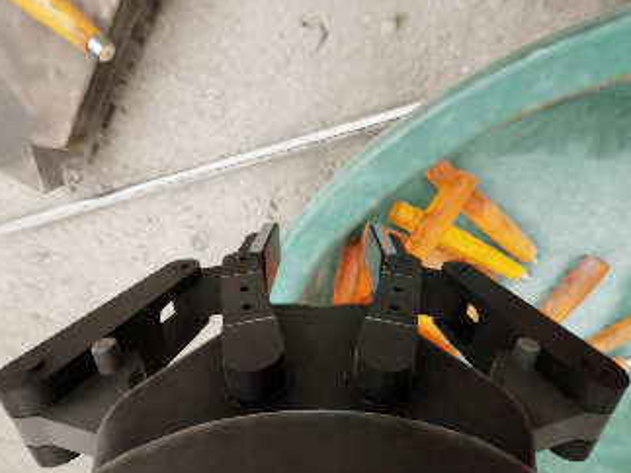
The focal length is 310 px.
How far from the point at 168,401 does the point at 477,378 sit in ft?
0.208

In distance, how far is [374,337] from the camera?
64 mm

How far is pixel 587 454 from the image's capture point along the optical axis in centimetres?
6.7

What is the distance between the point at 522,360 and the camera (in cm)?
7.2

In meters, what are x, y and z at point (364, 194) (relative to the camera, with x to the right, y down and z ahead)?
(0.031, -0.025, 0.186)

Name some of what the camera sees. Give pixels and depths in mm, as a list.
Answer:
- wooden handle [422,243]: 314 mm
- wooden rod [348,274]: 335 mm
- long rod [331,131]: 326 mm

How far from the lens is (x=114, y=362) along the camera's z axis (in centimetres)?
7.6

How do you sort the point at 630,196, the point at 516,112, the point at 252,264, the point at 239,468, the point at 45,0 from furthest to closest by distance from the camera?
the point at 630,196 → the point at 45,0 → the point at 516,112 → the point at 252,264 → the point at 239,468

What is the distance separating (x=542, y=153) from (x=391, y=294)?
0.328 m

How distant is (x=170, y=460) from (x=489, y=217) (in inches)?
14.03

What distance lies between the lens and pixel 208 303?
0.113m

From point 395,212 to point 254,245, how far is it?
0.780ft

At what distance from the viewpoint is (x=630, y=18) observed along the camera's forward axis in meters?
0.128

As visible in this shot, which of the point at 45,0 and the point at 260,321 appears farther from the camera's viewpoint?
the point at 45,0

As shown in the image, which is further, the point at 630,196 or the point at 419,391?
the point at 630,196

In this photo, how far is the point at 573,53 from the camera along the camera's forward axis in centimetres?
13.7

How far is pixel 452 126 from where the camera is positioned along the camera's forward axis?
0.524 ft

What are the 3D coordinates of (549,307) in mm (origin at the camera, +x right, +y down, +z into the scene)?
(301, 91, 373)
